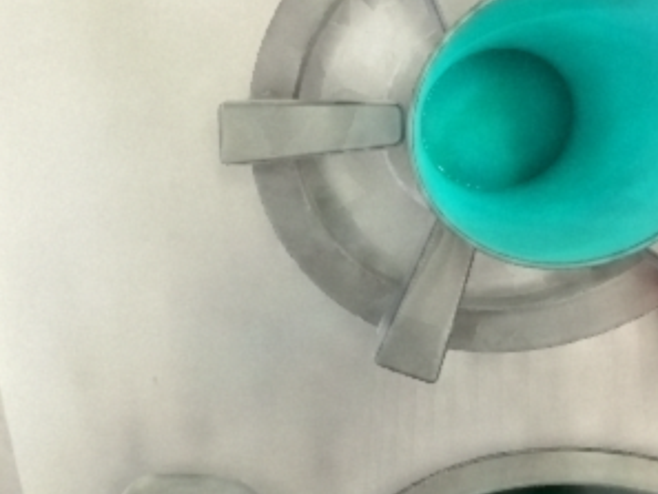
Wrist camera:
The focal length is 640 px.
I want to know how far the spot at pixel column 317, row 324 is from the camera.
0.211 meters.
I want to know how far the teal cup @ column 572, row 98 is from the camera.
0.179 meters.
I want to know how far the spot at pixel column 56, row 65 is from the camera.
0.199 meters.
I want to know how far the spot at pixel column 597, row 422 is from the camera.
0.212 meters.
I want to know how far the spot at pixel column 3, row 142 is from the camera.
0.205 meters.
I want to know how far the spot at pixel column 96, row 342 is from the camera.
0.217 meters.
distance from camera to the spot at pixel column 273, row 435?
0.220 meters.
